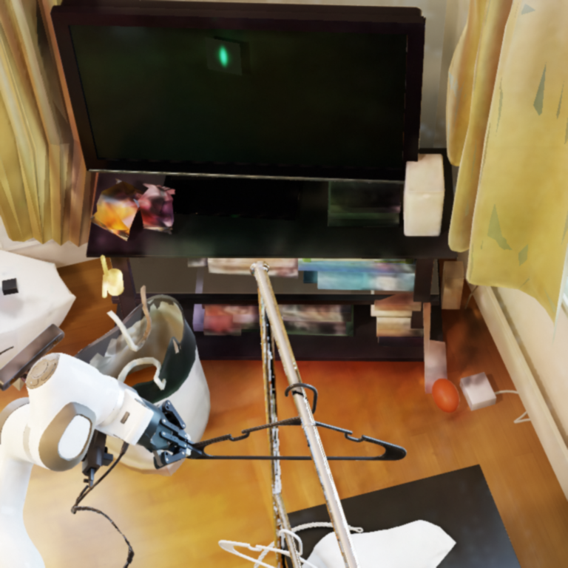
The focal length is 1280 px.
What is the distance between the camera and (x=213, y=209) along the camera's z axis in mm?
3771

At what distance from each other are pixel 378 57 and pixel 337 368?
1.15 meters

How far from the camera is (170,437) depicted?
2182 millimetres

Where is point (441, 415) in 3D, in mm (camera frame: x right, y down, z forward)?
(489, 406, 3964)

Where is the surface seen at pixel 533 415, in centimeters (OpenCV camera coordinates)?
(75.9, 39.9, 389.7)

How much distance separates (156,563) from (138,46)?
1471 millimetres

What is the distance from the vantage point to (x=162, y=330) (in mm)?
3903

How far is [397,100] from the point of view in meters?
3.43

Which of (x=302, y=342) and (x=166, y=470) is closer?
(x=166, y=470)

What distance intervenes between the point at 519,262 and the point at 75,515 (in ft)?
4.98

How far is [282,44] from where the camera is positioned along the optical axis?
10.872ft

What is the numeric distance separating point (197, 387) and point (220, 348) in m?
0.30

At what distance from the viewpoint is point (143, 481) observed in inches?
151.90

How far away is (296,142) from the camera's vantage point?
360.5cm

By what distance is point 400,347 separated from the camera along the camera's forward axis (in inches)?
161.11

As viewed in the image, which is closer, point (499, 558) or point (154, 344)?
point (499, 558)

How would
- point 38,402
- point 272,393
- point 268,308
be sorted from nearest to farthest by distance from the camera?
point 38,402
point 268,308
point 272,393
